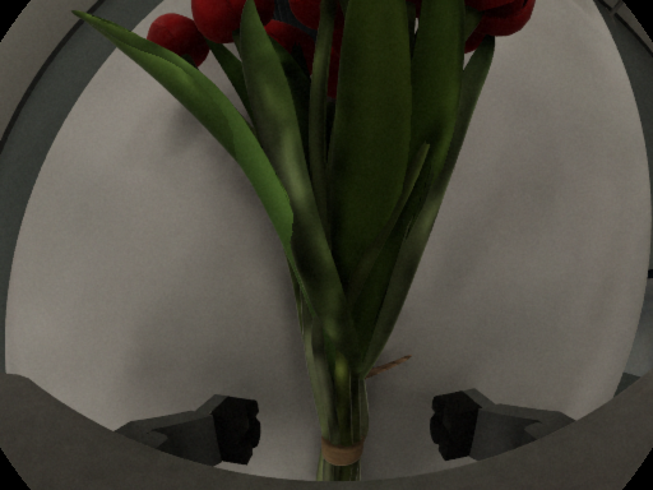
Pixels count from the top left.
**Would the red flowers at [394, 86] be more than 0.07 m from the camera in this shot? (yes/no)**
No.

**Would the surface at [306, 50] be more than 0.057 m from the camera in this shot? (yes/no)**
Yes.

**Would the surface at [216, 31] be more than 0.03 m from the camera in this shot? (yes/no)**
Yes.

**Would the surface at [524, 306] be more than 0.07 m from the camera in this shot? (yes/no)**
Yes.

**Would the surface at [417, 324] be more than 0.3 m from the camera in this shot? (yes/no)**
No.

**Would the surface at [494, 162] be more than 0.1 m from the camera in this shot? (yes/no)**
Yes.

